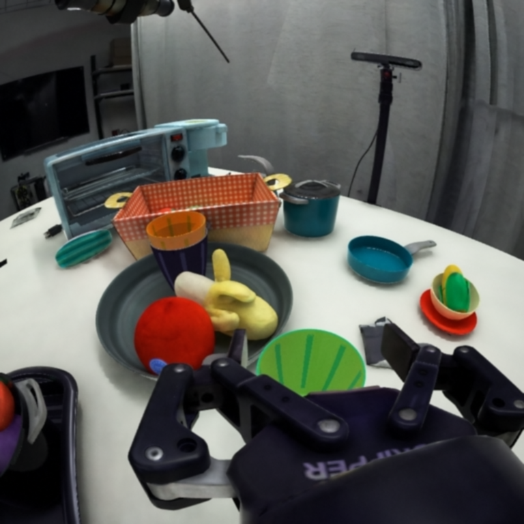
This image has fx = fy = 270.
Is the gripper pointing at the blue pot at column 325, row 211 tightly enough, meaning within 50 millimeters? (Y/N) N.
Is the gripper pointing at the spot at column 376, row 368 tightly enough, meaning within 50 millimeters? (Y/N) N.
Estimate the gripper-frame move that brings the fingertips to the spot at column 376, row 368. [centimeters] Right by 9 centimeters, down by 9 centimeters and forward by 8 centimeters.
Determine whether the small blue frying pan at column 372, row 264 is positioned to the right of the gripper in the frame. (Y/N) Y.
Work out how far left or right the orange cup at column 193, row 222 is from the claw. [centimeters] Left by 13 centimeters.
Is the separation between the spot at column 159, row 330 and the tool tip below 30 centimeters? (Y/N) Y.
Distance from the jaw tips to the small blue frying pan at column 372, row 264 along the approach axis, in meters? ~0.26 meters.
